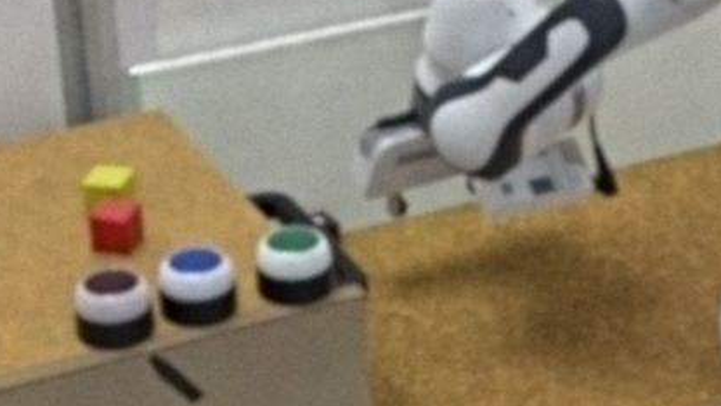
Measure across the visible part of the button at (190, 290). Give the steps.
Physical span ≈ 6.4 cm
Endpoints: (157, 293), (237, 287)
Apparent span = √((237 - 157)² + (293 - 287)²) = 80 px
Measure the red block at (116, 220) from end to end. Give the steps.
Physical span ≈ 4.8 cm
Endpoints: (116, 199), (116, 254)
Apparent span = 254 - 199 = 55 px
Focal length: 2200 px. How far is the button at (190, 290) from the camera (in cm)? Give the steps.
Distance from the camera = focal length × physical span / apparent span = 2200 × 6.4 / 80 = 176.0 cm
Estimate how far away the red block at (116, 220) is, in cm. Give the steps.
Distance from the camera = focal length × physical span / apparent span = 2200 × 4.8 / 55 = 192.0 cm
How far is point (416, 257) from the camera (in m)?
2.28
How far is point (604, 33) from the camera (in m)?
1.83
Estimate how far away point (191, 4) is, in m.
2.16
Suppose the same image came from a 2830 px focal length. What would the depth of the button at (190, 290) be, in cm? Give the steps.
Distance from the camera = focal length × physical span / apparent span = 2830 × 6.4 / 80 = 226.4 cm
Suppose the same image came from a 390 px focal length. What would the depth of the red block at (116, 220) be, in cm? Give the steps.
Distance from the camera = focal length × physical span / apparent span = 390 × 4.8 / 55 = 34.0 cm
